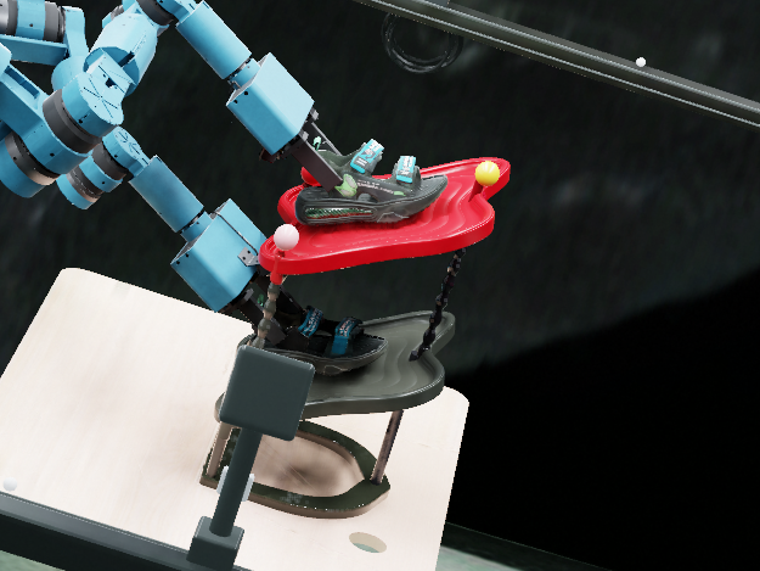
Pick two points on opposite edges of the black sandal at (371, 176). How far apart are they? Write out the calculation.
Real size: about 10.3 cm
Edge pixels: (370, 221), (372, 138)
Apparent size = sqrt((372 - 370)^2 + (221 - 138)^2) = 83 px
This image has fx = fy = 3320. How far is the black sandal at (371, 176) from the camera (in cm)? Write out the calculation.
Distance from the camera = focal length * real size / apparent size = 3320 * 10.3 / 83 = 412.0 cm
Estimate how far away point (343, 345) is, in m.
4.13
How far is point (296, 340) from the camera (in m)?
4.15
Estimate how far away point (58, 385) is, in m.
4.26
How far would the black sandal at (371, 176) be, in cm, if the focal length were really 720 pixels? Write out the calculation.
Distance from the camera = focal length * real size / apparent size = 720 * 10.3 / 83 = 89.3 cm
